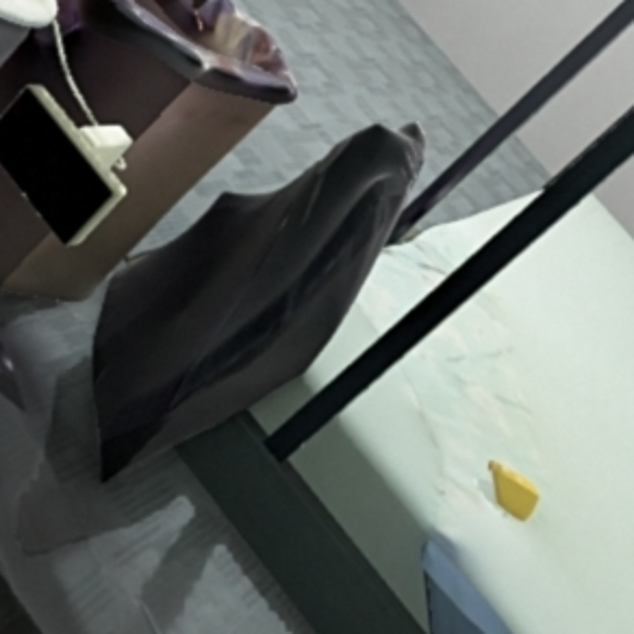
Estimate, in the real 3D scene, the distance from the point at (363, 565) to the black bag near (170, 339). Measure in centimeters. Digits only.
31

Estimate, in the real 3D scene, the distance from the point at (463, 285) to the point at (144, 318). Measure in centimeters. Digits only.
38

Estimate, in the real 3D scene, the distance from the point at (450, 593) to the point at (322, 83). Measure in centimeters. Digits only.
156

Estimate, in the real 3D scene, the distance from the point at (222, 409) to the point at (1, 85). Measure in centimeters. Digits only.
41

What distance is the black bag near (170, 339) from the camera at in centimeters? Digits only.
123

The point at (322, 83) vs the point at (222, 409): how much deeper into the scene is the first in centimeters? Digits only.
133

